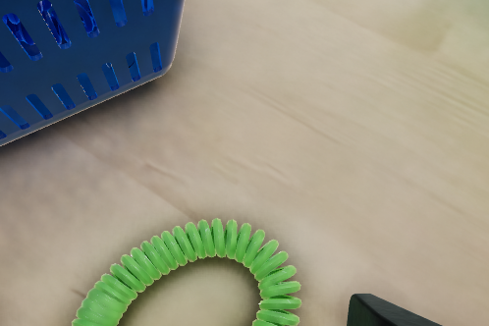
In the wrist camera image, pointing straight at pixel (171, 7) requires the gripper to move up.
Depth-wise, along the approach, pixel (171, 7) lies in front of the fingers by 3 centimetres.
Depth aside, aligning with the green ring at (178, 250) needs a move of 0 centimetres to the right and 1 centimetre up.
